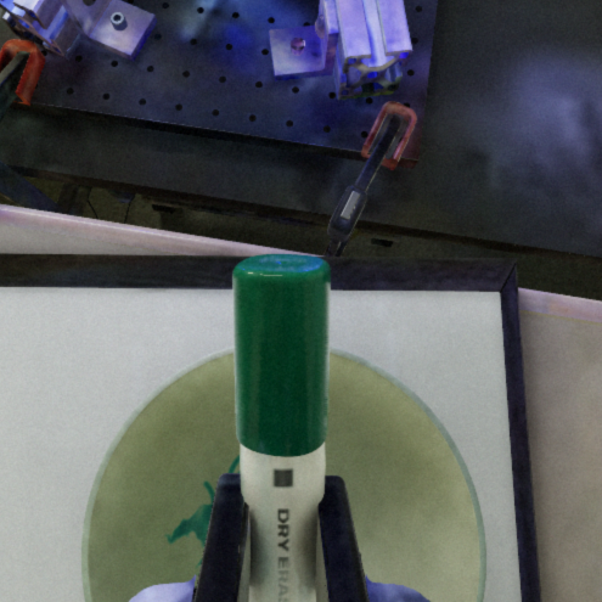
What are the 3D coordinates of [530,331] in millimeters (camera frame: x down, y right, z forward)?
(18, 136, 280)

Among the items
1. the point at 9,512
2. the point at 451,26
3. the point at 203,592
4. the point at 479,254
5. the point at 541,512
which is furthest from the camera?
the point at 479,254

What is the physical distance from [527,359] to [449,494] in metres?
0.120

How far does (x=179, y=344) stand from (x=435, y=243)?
91.8cm

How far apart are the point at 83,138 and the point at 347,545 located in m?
0.323

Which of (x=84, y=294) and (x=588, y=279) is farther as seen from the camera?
(x=588, y=279)

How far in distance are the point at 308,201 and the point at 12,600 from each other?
281 millimetres

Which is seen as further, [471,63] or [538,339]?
[471,63]

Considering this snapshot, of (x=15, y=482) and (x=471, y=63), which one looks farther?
(x=471, y=63)

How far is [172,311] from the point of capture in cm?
26.1

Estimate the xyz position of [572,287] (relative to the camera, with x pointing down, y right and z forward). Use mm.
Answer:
(-32, 612, 1075)

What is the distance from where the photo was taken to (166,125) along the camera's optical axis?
0.310 metres

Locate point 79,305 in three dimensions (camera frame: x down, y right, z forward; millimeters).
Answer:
(3, -127, 259)

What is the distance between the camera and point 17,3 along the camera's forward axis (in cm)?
26.6

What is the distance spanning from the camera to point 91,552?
0.172 metres

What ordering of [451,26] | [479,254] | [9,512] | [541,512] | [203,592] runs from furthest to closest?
[479,254] > [451,26] > [541,512] > [9,512] > [203,592]

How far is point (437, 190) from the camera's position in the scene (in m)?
0.320

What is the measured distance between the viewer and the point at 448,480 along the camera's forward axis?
0.628ft

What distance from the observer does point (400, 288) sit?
26.7 centimetres

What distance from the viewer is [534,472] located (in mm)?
268

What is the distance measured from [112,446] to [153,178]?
199 mm

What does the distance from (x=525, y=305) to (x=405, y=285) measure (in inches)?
3.04

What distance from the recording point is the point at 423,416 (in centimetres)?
18.5
